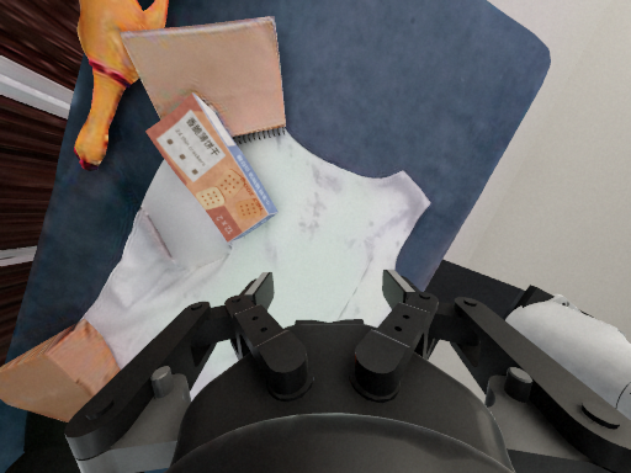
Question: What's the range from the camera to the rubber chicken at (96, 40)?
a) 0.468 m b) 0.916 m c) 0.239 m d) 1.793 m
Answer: c

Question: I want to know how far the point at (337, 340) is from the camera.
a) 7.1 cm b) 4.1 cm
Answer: a

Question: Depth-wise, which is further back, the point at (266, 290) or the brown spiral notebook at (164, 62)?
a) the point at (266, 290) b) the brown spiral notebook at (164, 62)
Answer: b

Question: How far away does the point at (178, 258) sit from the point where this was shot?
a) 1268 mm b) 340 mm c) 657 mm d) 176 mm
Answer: b

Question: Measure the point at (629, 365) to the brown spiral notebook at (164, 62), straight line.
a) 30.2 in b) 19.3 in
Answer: a

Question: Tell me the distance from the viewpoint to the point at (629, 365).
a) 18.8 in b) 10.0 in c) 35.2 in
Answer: b

